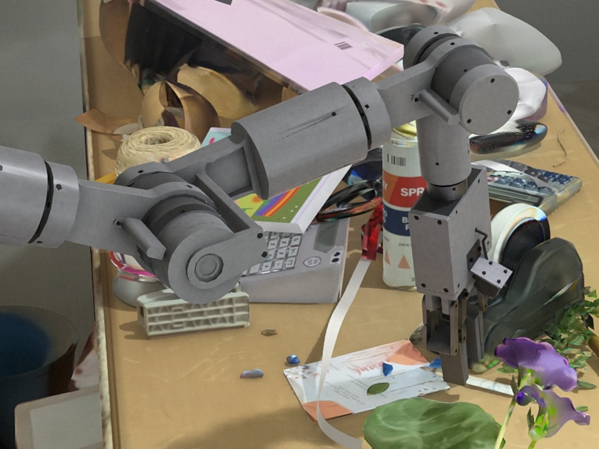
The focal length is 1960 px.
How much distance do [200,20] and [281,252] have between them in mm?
409

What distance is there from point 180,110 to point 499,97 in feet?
2.950

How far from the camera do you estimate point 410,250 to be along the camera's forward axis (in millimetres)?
2111

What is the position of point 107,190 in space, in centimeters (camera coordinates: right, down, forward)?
(-14.9, -2.6, 152.3)

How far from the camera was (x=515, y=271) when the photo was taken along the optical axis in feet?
6.561

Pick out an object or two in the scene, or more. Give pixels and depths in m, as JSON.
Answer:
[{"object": "green leaf cuttings", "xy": [574, 331], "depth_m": 1.977}, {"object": "white writing utensil", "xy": [477, 381], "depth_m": 1.937}]

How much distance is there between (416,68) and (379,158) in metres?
0.609

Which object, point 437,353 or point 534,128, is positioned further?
point 534,128

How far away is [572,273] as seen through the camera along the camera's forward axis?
203.3cm

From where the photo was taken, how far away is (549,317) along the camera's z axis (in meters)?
2.027

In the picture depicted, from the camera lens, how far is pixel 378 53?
2.320m

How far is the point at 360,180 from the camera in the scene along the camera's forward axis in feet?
7.434

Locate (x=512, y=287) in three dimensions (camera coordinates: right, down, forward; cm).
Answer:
(21.7, 6.5, 199.6)

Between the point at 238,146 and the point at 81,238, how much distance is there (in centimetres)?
16.9

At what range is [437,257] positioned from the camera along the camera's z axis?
5.916ft

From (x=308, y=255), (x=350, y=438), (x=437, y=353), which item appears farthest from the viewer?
(x=308, y=255)

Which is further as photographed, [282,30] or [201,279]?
[282,30]

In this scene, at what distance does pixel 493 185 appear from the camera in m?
2.323
